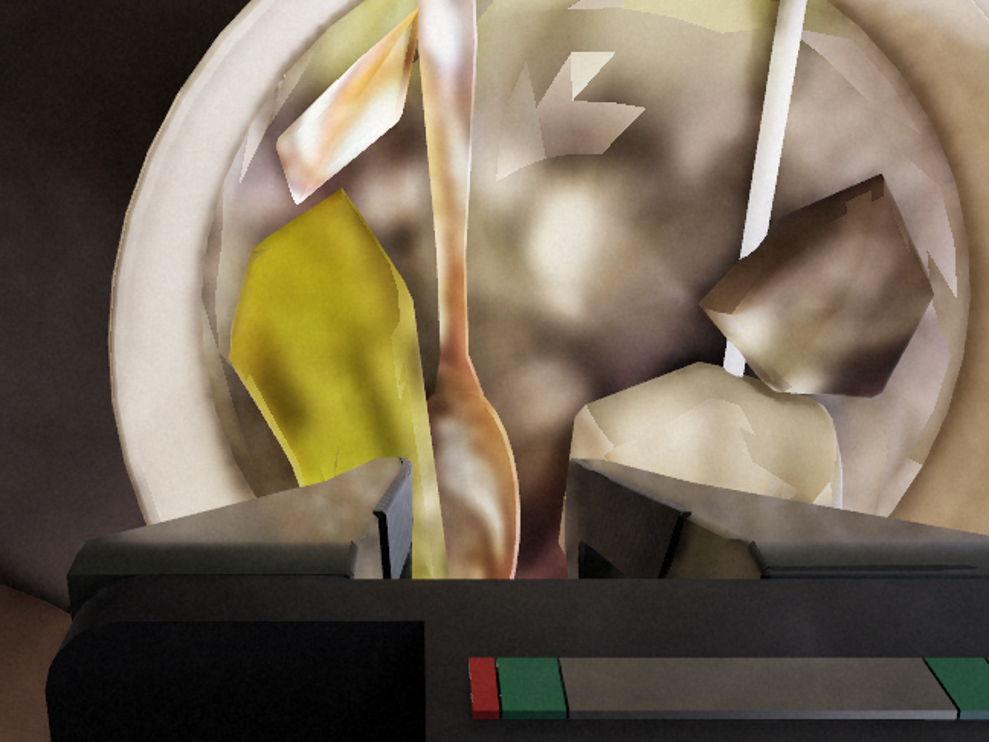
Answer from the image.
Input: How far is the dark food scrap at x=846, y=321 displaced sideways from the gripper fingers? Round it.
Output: right by 9 centimetres
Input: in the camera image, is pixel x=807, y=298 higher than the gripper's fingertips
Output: yes
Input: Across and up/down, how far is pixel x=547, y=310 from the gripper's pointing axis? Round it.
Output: right by 2 centimetres, then down by 1 centimetre
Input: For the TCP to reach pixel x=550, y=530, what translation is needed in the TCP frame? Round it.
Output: right by 2 centimetres, then down by 7 centimetres, then forward by 11 centimetres
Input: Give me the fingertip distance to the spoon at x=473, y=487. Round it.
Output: ~12 centimetres
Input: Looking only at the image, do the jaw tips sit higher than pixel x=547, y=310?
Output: no
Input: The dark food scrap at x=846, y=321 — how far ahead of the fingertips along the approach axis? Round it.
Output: ~11 centimetres
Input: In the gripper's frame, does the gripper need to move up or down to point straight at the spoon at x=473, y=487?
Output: down
